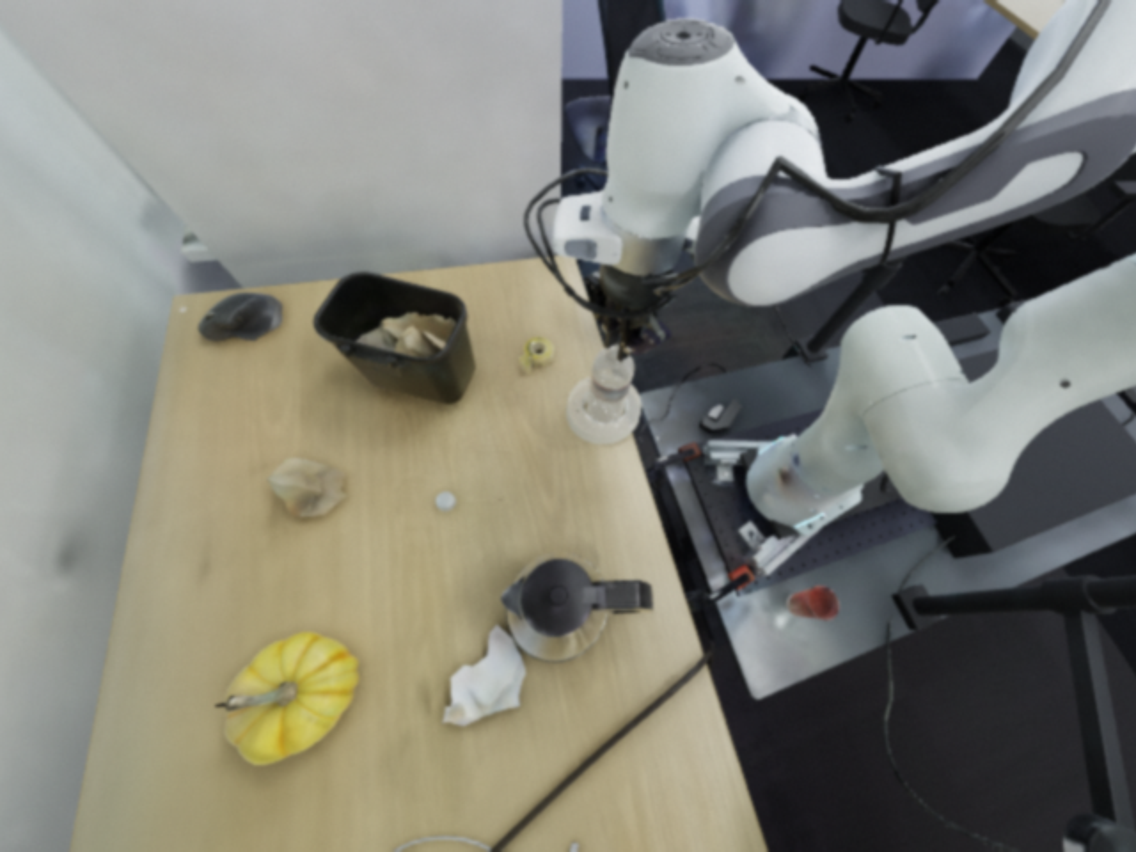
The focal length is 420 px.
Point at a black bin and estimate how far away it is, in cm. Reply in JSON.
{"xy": [423, 377], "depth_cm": 63.5}
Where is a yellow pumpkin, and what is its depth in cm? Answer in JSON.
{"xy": [304, 712], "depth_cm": 47.8}
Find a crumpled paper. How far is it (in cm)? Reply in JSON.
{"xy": [322, 492], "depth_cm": 62.8}
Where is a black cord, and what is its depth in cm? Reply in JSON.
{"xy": [568, 781], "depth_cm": 52.0}
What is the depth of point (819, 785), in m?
1.25
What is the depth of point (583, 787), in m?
0.53
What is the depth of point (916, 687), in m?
1.41
